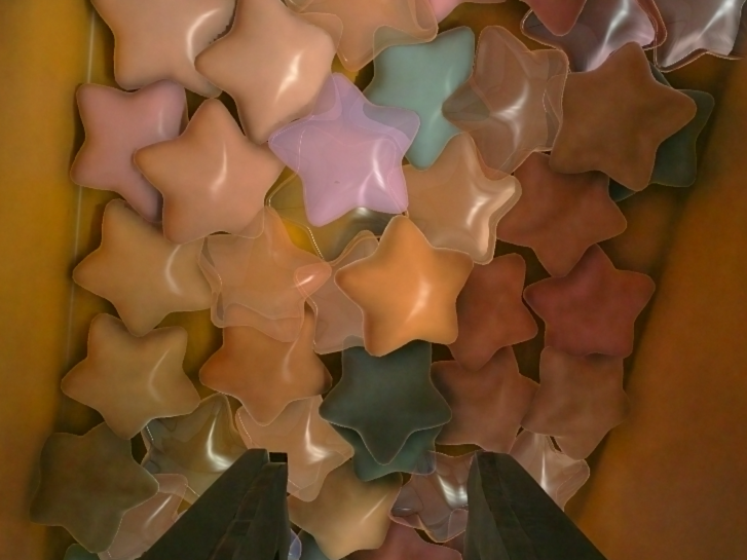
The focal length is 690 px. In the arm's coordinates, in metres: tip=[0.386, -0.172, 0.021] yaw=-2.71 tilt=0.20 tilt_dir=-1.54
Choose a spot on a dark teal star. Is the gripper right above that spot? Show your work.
Dark teal star: at (401, 396)
Spot straight below the gripper: (372, 453)
Error right in the image ≈ 0.004 m
Error up in the image ≈ 0.010 m
Image right, in the arm's axes = (cos(yaw), sin(yaw)) = (cos(-2.71), sin(-2.71)) = (-0.908, -0.418)
Image up, in the arm's axes = (-sin(yaw), cos(yaw)) = (0.418, -0.908)
Move = error right * image right + error up * image up = 0.004 * (-0.908, -0.418) + 0.010 * (0.418, -0.908) = (0.001, -0.011) m
Goal = tip + move = (0.386, -0.172) + (0.001, -0.011) = (0.387, -0.183) m
Length of the move = sqrt(0.001^2 + (-0.011)^2) = 0.011 m
Lined up (within 0.02 m)? 0.011 < 0.02, so yes
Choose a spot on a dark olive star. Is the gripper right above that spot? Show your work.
Dark olive star: at (103, 481)
Spot straight below the gripper: (372, 453)
Error right in the image ≈ -0.043 m
Error up in the image ≈ -0.003 m
Image right, in the arm's axes = (cos(yaw), sin(yaw)) = (cos(-2.71), sin(-2.71)) = (-0.908, -0.418)
Image up, in the arm's axes = (-sin(yaw), cos(yaw)) = (0.418, -0.908)
Move = error right * image right + error up * image up = -0.043 * (-0.908, -0.418) + (-0.003) * (0.418, -0.908) = (0.038, 0.021) m
Goal = tip + move = (0.386, -0.172) + (0.038, 0.021) = (0.424, -0.151) m
Length of the move = sqrt(0.038^2 + 0.021^2) = 0.043 m
Lined up (within 0.02 m)? 0.043 >= 0.02, so no
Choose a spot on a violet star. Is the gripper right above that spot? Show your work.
Violet star: at (357, 146)
Spot straight below the gripper: (372, 453)
Error right in the image ≈ -0.002 m
Error up in the image ≈ 0.050 m
Image right, in the arm's axes = (cos(yaw), sin(yaw)) = (cos(-2.71), sin(-2.71)) = (-0.908, -0.418)
Image up, in the arm's axes = (-sin(yaw), cos(yaw)) = (0.418, -0.908)
Move = error right * image right + error up * image up = -0.002 * (-0.908, -0.418) + 0.050 * (0.418, -0.908) = (0.023, -0.045) m
Goal = tip + move = (0.386, -0.172) + (0.023, -0.045) = (0.409, -0.217) m
Length of the move = sqrt(0.023^2 + (-0.045)^2) = 0.051 m
Lined up (within 0.02 m)? 0.051 >= 0.02, so no
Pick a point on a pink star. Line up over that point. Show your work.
Pink star: at (150, 107)
Spot straight below the gripper: (372, 453)
Error right in the image ≈ -0.031 m
Error up in the image ≈ 0.054 m
Image right, in the arm's axes = (cos(yaw), sin(yaw)) = (cos(-2.71), sin(-2.71)) = (-0.908, -0.418)
Image up, in the arm's axes = (-sin(yaw), cos(yaw)) = (0.418, -0.908)
Move = error right * image right + error up * image up = -0.031 * (-0.908, -0.418) + 0.054 * (0.418, -0.908) = (0.051, -0.036) m
Goal = tip + move = (0.386, -0.172) + (0.051, -0.036) = (0.437, -0.208) m
Length of the move = sqrt(0.051^2 + (-0.036)^2) = 0.062 m
Lined up before moving (within 0.02 m)? 0.062 >= 0.02, so no
